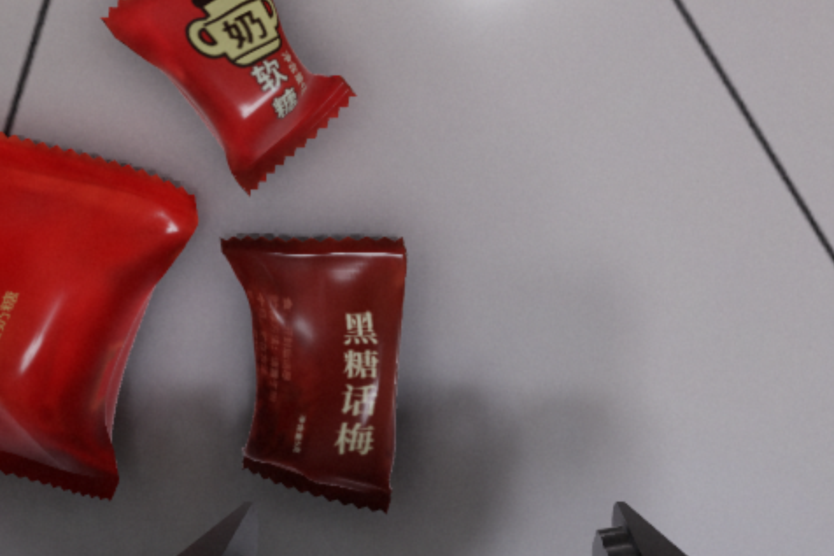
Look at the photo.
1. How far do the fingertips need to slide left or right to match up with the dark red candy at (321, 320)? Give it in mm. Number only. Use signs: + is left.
21
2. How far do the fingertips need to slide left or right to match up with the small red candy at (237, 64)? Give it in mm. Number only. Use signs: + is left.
33
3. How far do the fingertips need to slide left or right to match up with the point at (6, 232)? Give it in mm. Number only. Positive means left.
74
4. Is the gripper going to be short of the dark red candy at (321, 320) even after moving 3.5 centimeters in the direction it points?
yes
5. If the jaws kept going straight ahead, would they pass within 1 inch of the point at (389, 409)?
yes
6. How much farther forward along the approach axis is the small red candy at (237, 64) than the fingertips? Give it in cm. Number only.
6.0
